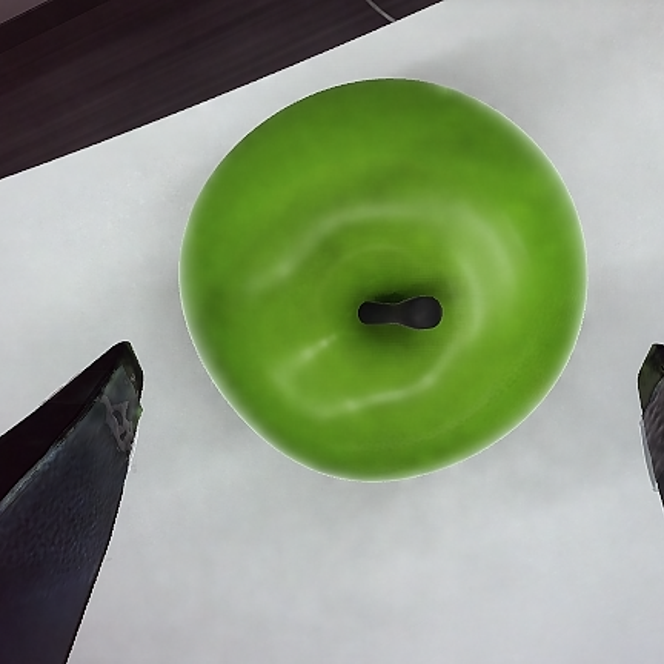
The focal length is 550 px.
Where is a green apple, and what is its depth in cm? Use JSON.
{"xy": [418, 257], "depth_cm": 8.6}
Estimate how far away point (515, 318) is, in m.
0.09
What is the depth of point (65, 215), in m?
0.15
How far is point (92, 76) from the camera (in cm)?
75.4
